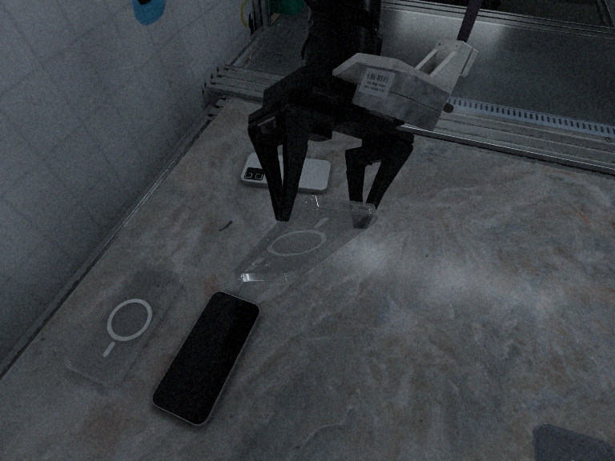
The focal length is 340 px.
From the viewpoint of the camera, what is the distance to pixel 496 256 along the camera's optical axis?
487 mm

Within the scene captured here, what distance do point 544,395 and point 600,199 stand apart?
1.155 ft

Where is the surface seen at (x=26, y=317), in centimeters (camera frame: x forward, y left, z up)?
(49.2, 40.8, -12.6)

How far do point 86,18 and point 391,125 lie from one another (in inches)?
18.28

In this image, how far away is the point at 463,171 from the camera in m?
0.584

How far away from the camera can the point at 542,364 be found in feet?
1.320

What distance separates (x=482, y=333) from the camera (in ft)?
1.392

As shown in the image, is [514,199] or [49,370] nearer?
[49,370]

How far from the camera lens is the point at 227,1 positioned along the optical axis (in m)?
0.749

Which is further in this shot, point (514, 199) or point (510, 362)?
point (514, 199)

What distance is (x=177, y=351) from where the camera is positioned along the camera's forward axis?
0.415 m

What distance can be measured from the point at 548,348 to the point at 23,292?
0.700 meters

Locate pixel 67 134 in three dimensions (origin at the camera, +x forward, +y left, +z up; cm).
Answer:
(47.9, 33.9, 13.6)

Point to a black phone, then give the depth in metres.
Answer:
(226, 342), 0.412 metres

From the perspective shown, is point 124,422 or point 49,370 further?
point 49,370

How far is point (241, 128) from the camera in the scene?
2.150 feet

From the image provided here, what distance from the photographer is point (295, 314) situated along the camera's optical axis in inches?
17.32

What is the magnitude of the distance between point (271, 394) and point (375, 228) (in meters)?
0.273
